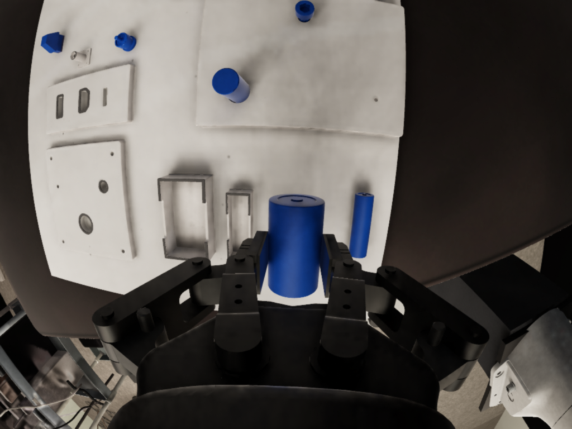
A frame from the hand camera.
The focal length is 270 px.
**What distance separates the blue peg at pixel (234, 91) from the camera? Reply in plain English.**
Close to 139 mm.

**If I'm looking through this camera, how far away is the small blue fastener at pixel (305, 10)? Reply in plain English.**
Depth: 141 mm.

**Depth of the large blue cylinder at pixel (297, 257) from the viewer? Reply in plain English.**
The large blue cylinder at pixel (297, 257) sits about 149 mm away.

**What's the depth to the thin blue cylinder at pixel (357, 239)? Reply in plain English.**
Around 196 mm.

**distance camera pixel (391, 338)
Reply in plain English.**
I'd say 98 mm.

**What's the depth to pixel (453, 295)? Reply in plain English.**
It's 447 mm away.

